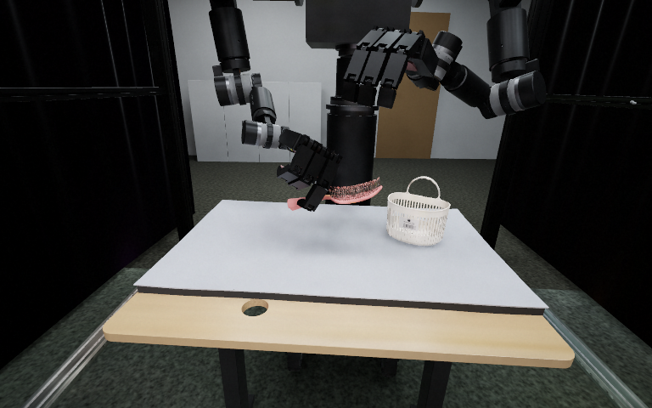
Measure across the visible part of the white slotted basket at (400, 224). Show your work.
Actual size ≈ 15.2 cm
Edges: (387, 208), (448, 213)
Size in pixels = √((448 − 387)² + (213 − 208)²) = 61 px
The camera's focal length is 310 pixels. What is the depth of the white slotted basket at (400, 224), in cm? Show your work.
Depth = focal length × actual size / size in pixels = 310 × 15.2 / 61 = 77.2 cm
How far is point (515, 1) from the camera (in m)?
0.915
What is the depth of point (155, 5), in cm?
163.7
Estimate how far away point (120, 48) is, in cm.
171.8
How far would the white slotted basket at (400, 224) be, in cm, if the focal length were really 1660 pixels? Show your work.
Depth = focal length × actual size / size in pixels = 1660 × 15.2 / 61 = 413.6 cm
